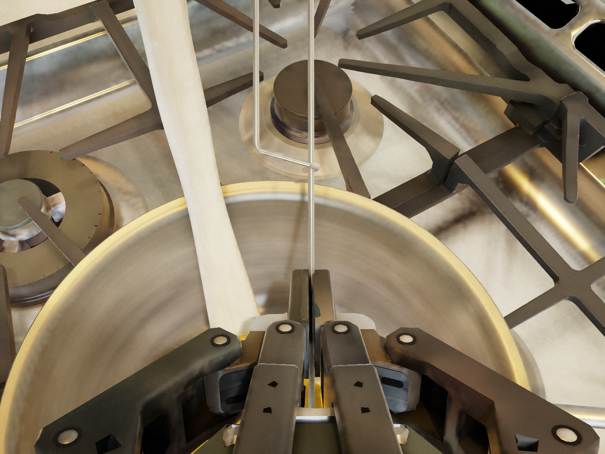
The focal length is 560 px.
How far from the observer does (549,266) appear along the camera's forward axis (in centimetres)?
32.6

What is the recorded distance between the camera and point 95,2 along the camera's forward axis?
45.5cm

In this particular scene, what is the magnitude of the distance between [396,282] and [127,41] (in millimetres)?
297

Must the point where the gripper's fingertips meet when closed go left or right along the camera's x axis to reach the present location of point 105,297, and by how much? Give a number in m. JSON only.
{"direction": "left", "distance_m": 0.081}

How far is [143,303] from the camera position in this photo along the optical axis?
0.248 m

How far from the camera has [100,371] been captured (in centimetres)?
24.0

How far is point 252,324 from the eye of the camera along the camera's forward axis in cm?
17.6

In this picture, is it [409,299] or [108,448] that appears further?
[409,299]

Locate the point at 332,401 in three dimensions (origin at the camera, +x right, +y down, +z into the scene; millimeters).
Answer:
(7, 43, 138)

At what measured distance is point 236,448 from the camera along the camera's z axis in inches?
4.63

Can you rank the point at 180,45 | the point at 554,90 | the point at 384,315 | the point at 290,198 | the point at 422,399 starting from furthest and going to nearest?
the point at 554,90
the point at 384,315
the point at 290,198
the point at 180,45
the point at 422,399

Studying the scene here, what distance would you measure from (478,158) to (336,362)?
29.0cm

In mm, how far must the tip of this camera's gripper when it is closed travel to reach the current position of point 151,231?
66

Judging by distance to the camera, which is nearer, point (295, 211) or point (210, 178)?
point (210, 178)

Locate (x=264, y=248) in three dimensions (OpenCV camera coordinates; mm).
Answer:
(-17, 10, 259)

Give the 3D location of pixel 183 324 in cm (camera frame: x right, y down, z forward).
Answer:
(-6.2, 5.1, 29.1)

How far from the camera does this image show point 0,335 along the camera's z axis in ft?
0.992

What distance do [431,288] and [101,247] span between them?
5.09 inches

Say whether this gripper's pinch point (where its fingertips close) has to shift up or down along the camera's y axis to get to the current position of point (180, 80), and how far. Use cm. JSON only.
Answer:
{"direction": "up", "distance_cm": 7.7}

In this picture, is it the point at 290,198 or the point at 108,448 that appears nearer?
the point at 108,448

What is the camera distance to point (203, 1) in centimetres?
45.0

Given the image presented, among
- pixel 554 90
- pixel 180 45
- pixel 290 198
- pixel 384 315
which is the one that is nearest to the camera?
pixel 180 45

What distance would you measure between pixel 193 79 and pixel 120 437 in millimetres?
125

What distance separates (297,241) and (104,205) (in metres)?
0.199

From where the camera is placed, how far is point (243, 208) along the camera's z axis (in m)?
0.230

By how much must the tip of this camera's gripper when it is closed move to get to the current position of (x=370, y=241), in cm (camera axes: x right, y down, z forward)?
(2.5, -1.9, 2.3)

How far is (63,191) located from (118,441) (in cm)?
31.2
